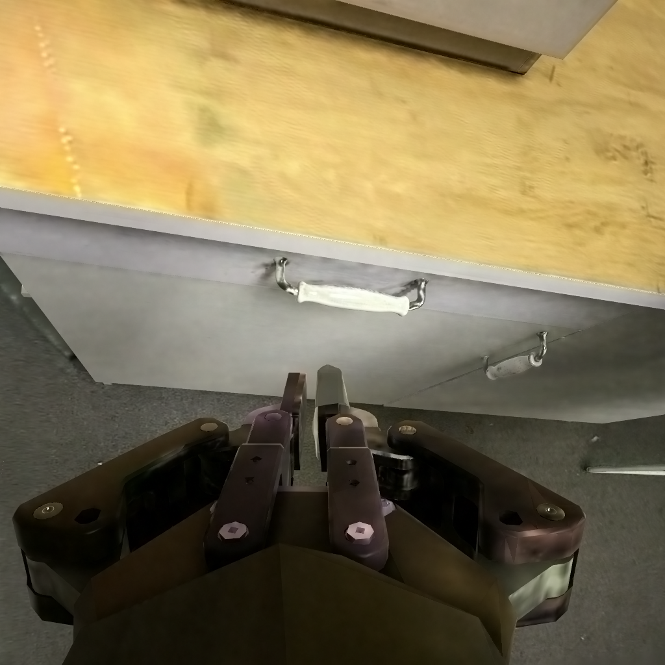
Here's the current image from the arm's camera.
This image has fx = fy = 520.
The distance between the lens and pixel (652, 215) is 45.9cm.
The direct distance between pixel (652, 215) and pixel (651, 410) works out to 82.2cm.
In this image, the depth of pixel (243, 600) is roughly 6.4cm.
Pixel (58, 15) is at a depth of 34.9cm.
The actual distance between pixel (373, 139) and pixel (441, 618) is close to 37.3cm.
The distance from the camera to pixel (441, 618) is 7.2cm.
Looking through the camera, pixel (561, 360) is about 74.2cm away.
